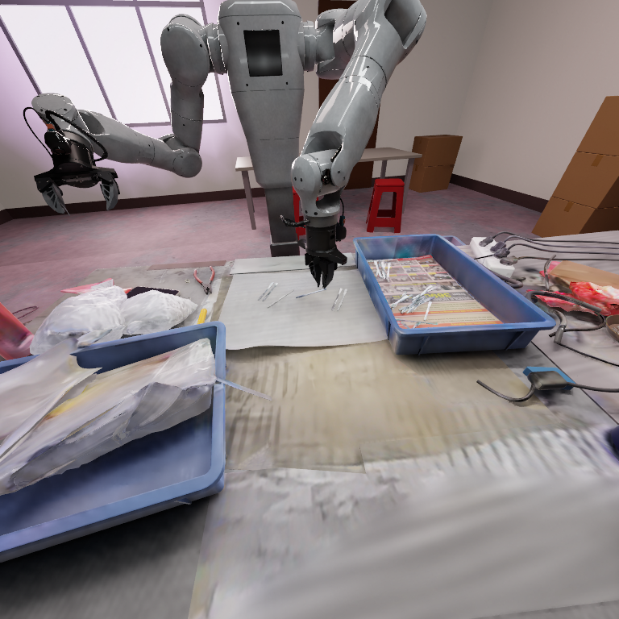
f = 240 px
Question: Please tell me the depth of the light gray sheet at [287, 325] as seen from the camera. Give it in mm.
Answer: 580 mm.

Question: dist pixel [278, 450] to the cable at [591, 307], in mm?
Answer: 716 mm.

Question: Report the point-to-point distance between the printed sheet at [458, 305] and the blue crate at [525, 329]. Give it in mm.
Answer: 169 mm.

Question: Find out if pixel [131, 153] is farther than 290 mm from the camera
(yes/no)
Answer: Yes.

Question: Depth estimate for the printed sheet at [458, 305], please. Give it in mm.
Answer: 606 mm.

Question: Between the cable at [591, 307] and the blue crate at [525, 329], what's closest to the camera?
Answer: The blue crate.

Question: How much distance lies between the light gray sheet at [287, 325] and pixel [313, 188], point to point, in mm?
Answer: 297 mm.

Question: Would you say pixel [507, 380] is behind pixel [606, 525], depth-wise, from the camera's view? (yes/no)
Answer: Yes.

